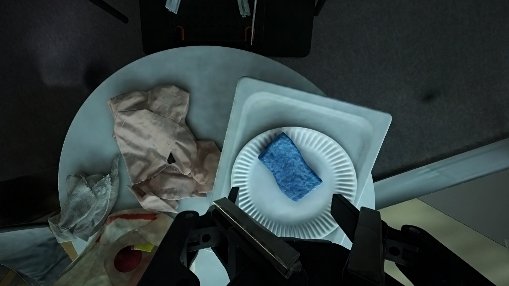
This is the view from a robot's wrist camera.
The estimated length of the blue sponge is 11.3 cm.
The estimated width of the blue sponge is 6.0 cm.
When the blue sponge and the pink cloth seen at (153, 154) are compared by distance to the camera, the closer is the blue sponge.
